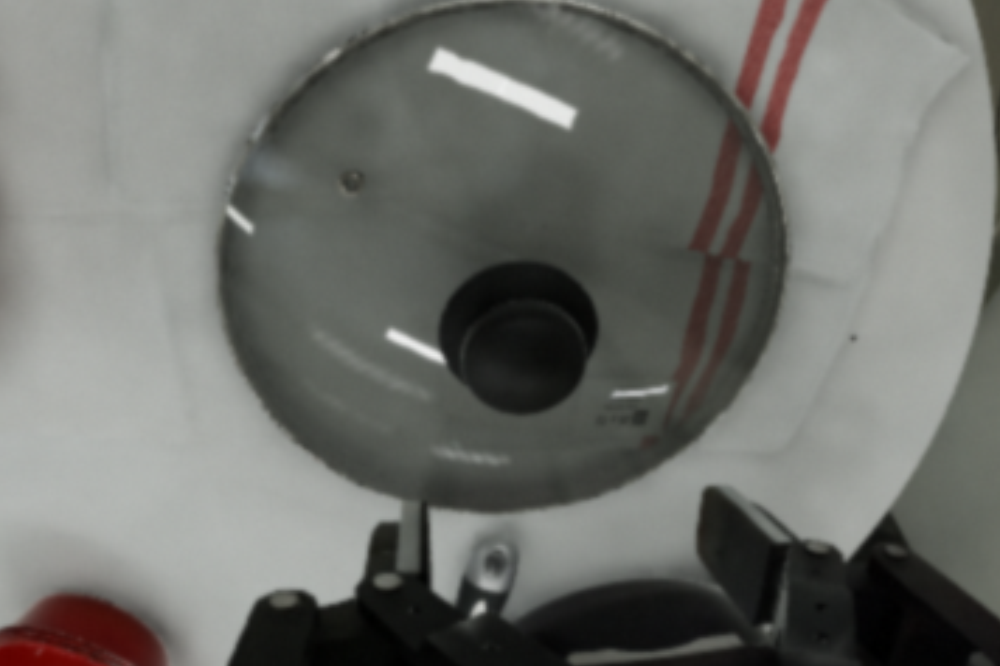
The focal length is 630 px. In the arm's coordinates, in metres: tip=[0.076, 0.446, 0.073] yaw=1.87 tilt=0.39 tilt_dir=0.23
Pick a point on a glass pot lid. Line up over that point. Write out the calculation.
Glass pot lid: pixel (521, 181)
Spot straight below the gripper: (533, 377)
Gap right in the image ≈ -0.005 m
Gap up in the image ≈ 0.060 m
Image right, in the arm's axes = (cos(yaw), sin(yaw)) = (cos(1.87), sin(1.87)) = (-0.295, 0.956)
Image up, in the arm's axes = (-sin(yaw), cos(yaw)) = (-0.956, -0.295)
Move = gap right * image right + gap up * image up = -0.005 * (-0.295, 0.956) + 0.060 * (-0.956, -0.295) = (-0.056, -0.022) m
New position = tip + move = (0.076, 0.446) + (-0.056, -0.022) = (0.020, 0.424) m
Length of the move = sqrt((-0.056)^2 + (-0.022)^2) = 0.060 m
Lined up before moving (within 0.02 m)? 0.060 >= 0.02, so no
